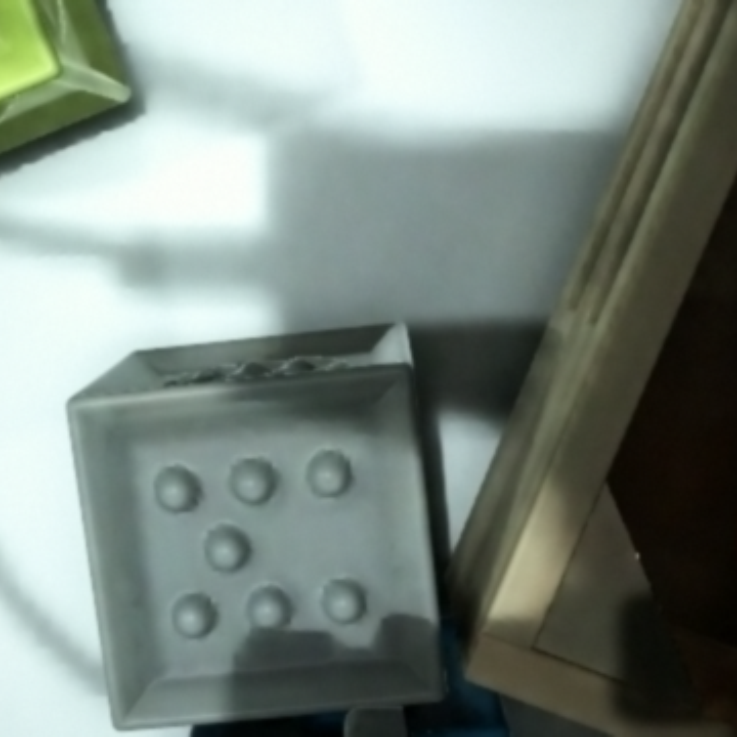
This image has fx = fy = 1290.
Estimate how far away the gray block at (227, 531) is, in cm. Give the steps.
Actual size ~ 5.4 cm
Edges: (86, 547), (427, 510)
Size in pixels = sqrt((427 - 86)**2 + (547 - 510)**2) = 343 px
Depth = focal length * actual size / size in pixels = 1290 * 5.4 / 343 = 20.3 cm
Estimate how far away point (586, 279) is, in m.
0.23
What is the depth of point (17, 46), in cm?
19.2
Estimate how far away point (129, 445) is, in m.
0.20
